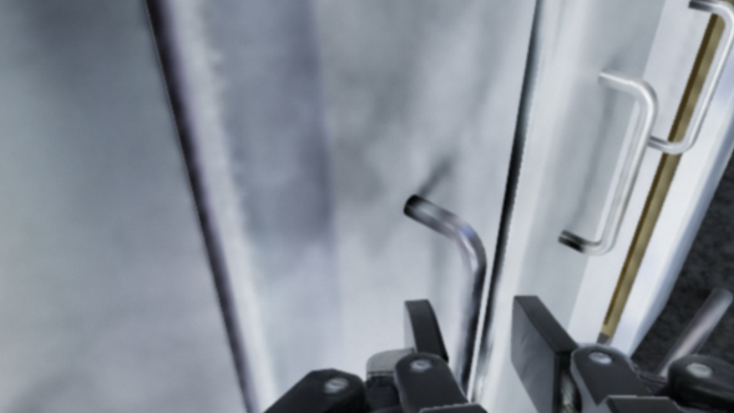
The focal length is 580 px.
1. Along the viewing direction, how far away is the spot at (658, 292), in meters? Answer in a sentence.
The depth of the spot at (658, 292) is 0.612 metres.
2. Please estimate how far the spot at (608, 286) lies from the spot at (300, 134). Report lengths in meters. Answer in a sentence.
The direct distance between the spot at (608, 286) and the spot at (300, 134) works out to 0.495 metres.
3. What's the range from the camera to the spot at (637, 212), in meters? Answer in a sentence.
The distance from the camera to the spot at (637, 212) is 0.516 metres.
4. i need the depth for the spot at (686, 338)
Report lengths in meters. Answer in a sentence.
The distance between the lens and the spot at (686, 338) is 0.718 metres.
5. Depth estimate for the spot at (180, 393), please. Report lengths in meters. Answer in a sentence.
From the viewpoint of this photo, the spot at (180, 393) is 0.161 metres away.
6. What is the depth value of the spot at (608, 286), in meters? Answer in a sentence.
The distance between the camera and the spot at (608, 286) comes out to 0.558 metres.
